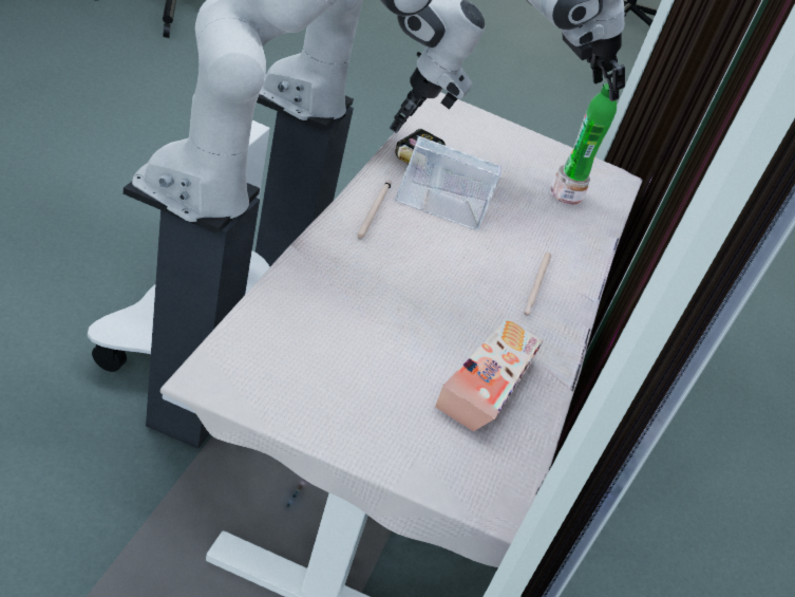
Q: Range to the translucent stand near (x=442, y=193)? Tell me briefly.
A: Depth: 1.96 meters.
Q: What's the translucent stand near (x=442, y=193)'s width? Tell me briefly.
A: It's about 0.20 meters across.
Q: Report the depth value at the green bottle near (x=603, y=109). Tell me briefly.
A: Somewhere near 2.02 meters.
